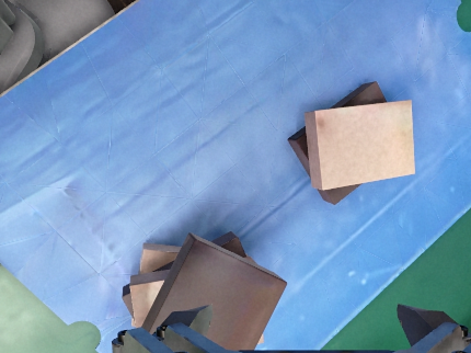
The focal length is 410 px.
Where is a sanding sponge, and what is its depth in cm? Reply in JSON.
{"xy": [369, 128], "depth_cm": 35.9}
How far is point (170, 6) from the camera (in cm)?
33.6
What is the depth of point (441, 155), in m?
0.45
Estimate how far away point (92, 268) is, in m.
0.35
